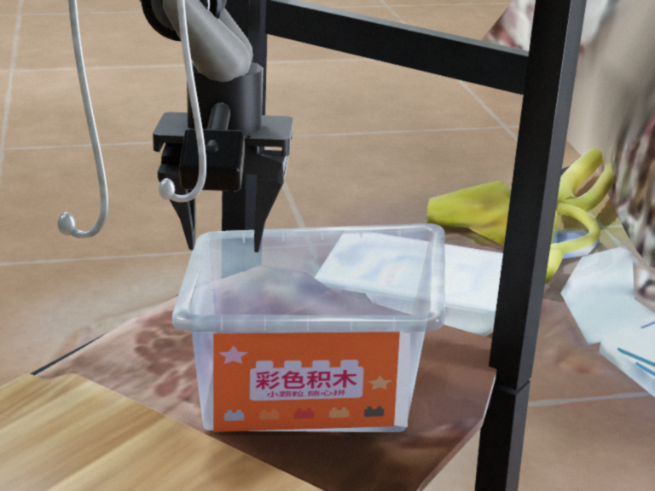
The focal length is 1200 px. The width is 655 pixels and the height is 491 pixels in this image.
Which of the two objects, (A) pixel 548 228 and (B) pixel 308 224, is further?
(B) pixel 308 224

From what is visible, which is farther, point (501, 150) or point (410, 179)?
point (501, 150)

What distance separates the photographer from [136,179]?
8.440ft

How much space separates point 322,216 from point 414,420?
1.46 metres

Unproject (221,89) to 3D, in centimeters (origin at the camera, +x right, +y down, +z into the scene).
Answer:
(-7.8, -11.4, 87.5)

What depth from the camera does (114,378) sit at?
1.03m

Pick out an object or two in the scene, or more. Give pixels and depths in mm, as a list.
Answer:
- clear plastic tub [282,342]: 914 mm

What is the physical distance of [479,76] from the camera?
3.259 ft

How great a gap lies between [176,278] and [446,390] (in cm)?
119.5

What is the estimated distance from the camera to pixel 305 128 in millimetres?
2894

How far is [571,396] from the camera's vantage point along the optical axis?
183.2 centimetres

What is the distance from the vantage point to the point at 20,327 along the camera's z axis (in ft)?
6.49

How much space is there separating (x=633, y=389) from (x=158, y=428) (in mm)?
1117

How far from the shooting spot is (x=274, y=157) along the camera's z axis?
35.34 inches

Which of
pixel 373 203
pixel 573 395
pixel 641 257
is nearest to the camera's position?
pixel 573 395

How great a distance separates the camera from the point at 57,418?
0.93 m

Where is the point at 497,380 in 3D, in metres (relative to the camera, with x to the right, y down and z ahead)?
(0.151, 0.120, 1.061)

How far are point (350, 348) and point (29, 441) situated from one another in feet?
0.83
